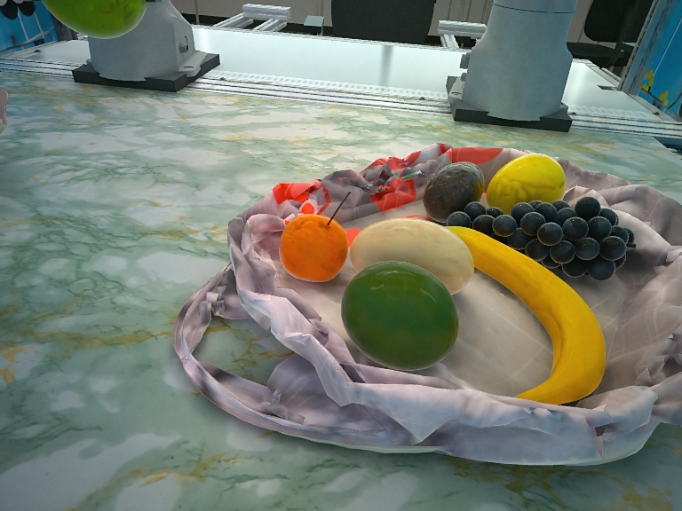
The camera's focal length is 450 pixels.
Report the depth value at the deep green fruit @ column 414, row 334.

25.5 centimeters

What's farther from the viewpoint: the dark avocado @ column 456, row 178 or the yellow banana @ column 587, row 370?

the dark avocado

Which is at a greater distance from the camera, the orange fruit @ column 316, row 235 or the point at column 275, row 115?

the point at column 275, row 115

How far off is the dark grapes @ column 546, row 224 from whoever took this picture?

35.1 centimeters

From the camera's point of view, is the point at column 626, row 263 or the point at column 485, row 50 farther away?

the point at column 485, row 50

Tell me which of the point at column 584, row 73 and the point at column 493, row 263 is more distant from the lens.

the point at column 584, row 73

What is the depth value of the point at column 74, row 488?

21.5 centimeters

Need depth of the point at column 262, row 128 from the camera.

62.0 centimeters

